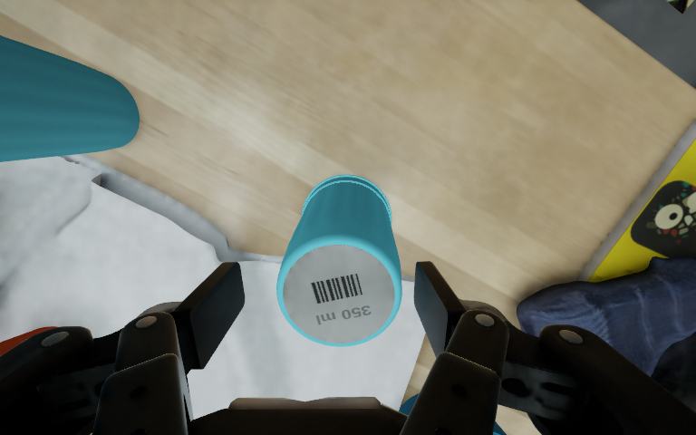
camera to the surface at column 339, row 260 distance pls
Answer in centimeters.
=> Approx. 10.7 centimeters
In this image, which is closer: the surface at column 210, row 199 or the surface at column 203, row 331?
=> The surface at column 203, row 331
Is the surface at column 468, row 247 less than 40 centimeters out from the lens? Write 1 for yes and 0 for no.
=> 1
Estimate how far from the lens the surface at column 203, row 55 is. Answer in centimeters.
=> Approx. 19.1 centimeters
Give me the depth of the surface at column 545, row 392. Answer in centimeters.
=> Approx. 6.5 centimeters
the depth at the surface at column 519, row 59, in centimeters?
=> Approx. 18.7 centimeters
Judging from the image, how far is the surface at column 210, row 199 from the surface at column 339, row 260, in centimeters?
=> Approx. 16.2 centimeters
